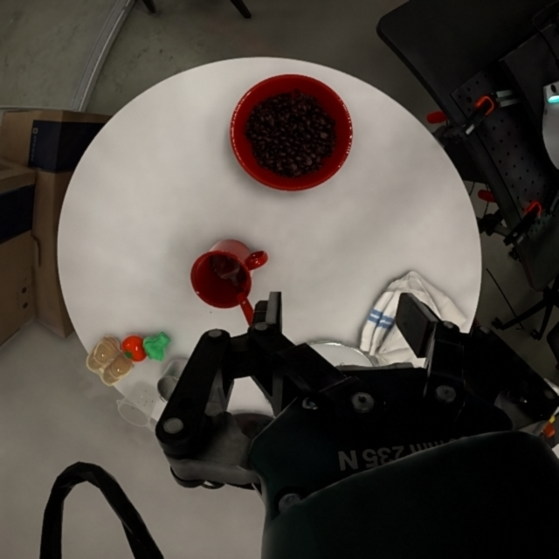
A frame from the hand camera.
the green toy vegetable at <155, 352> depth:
52.6 cm
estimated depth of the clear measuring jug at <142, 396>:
58.4 cm
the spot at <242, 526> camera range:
65.9 cm
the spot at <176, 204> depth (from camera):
45.2 cm
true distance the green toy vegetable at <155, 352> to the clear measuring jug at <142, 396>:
15.9 cm
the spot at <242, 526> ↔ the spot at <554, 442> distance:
133.2 cm
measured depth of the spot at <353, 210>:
43.9 cm
